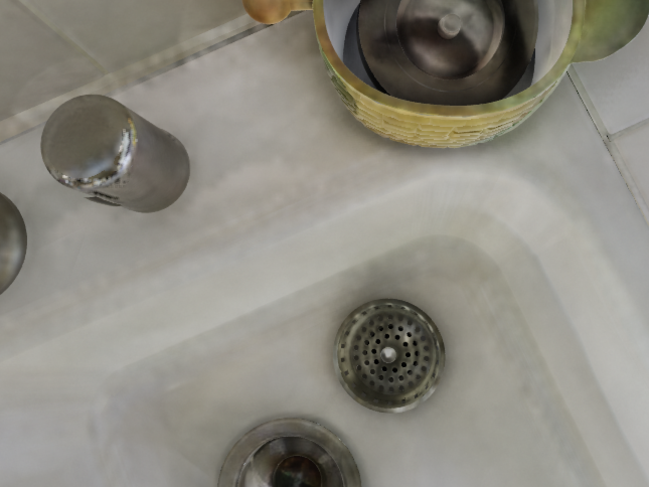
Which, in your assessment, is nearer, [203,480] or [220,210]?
[220,210]

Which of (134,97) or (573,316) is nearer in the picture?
(134,97)

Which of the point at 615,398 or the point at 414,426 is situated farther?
the point at 414,426

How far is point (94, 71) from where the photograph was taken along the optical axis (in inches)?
13.02

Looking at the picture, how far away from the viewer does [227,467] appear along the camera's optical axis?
51.5 cm

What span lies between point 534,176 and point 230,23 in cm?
17.5

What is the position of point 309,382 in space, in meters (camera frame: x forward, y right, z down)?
(0.514, -0.011, 0.110)

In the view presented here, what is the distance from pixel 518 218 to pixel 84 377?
1.036 feet

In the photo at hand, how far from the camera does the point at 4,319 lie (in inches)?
13.15

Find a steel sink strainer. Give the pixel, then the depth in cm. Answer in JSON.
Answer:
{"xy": [395, 356], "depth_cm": 47.6}

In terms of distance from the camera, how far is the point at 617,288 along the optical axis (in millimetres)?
307

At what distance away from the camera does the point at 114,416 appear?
1.706 feet

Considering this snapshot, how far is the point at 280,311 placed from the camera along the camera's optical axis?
1.663 feet

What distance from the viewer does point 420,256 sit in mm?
505

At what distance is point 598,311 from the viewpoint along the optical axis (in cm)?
32.6

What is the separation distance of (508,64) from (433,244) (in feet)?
0.779

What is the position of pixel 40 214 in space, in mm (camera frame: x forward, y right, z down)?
(338, -145, -15)

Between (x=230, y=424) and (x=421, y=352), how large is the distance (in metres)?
0.161
